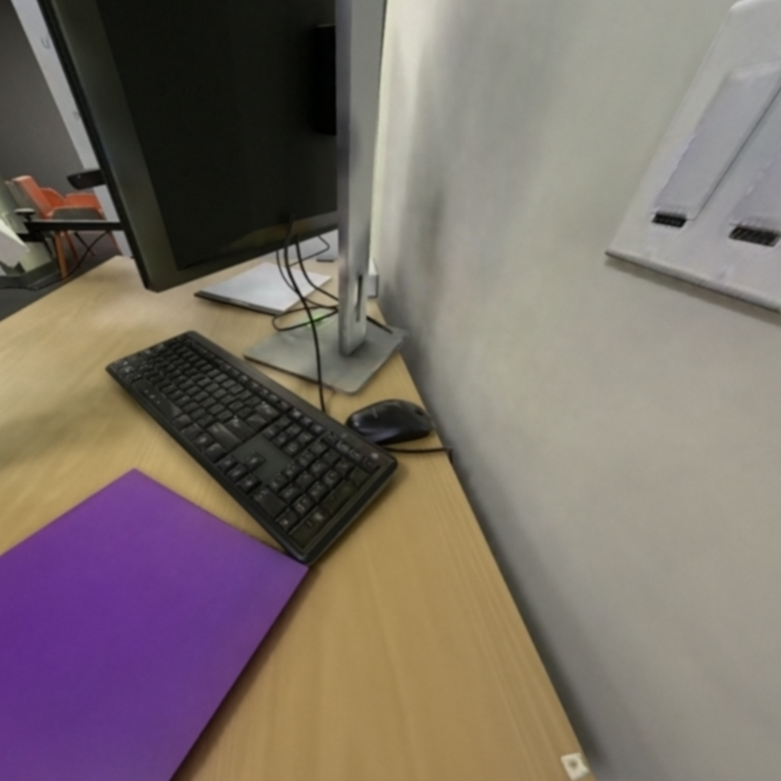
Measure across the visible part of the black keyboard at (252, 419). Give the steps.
Actual size: about 14.2 cm
Opposite edges: (204, 469), (285, 387)
Size in pixels = sqrt((285 - 204)^2 + (469 - 387)^2) = 115 px
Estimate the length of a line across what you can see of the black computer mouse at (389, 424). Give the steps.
Actual size: about 5.8 cm
Opposite edges: (385, 399), (393, 444)
Size in pixels = sqrt((393 - 385)^2 + (444 - 399)^2) = 46 px
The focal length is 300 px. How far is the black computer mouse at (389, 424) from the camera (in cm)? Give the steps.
Depth = focal length * actual size / size in pixels = 300 * 5.8 / 46 = 37.8 cm
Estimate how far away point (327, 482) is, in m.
0.30
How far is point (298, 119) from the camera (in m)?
0.32
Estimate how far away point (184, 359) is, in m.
0.46
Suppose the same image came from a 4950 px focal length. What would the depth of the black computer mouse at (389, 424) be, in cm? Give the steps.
Depth = focal length * actual size / size in pixels = 4950 * 5.8 / 46 = 624.1 cm
